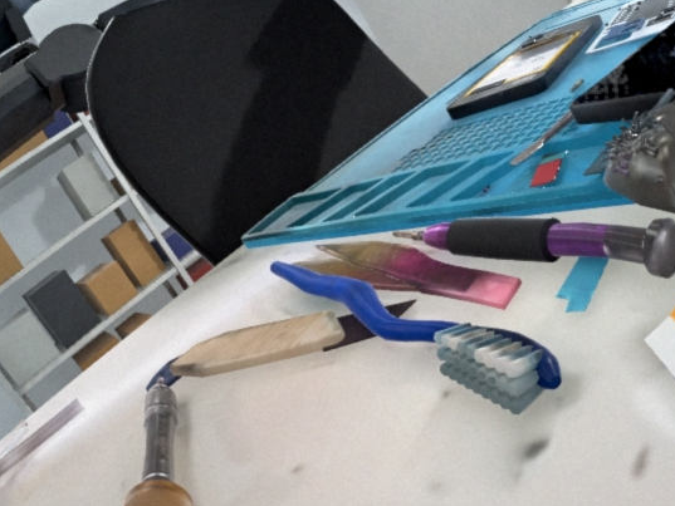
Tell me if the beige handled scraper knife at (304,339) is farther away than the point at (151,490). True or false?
true
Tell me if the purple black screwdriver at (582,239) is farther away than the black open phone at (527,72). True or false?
false
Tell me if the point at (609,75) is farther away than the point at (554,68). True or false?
false
